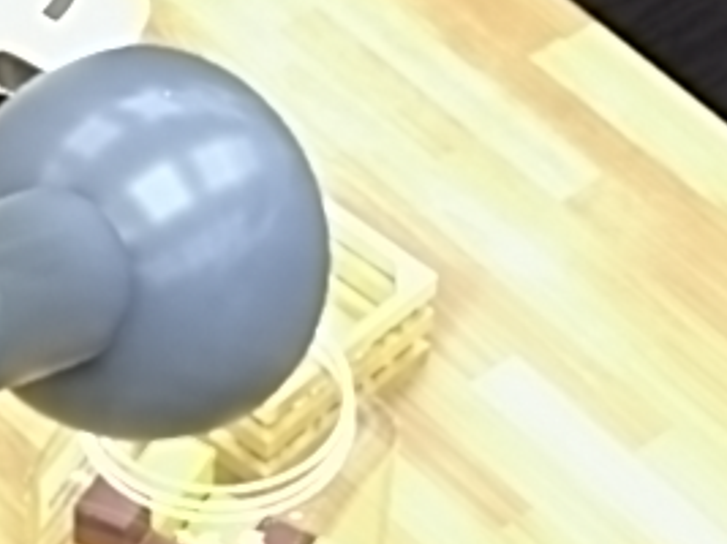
Q: Relative to the camera, is the spot at (x=526, y=20) nearer than the desk lamp near (x=148, y=265)? Reply YES or NO.
A: NO
Q: Estimate the camera's range to the spot at (x=197, y=191). Roughly is fine.
A: 7 ft
Q: Give me the direct distance from the spot at (x=499, y=131) to the desk lamp near (x=148, y=265). Roughly is fine.
A: 2 ft
Q: checking depth order, the spot at (x=447, y=341) or the spot at (x=148, y=338) nearer the camera?
A: The spot at (x=148, y=338)
Q: How far into the scene is the spot at (x=499, y=131), counting from the camera? Roughly is fine.
A: 9 ft
Q: Is the spot at (x=428, y=401) nearer the camera than the spot at (x=39, y=374) is? Reply YES or NO.
A: NO
Q: Straight-line distance, the spot at (x=39, y=374) to the spot at (x=526, y=20)? Roughly is fine.
A: 3 ft
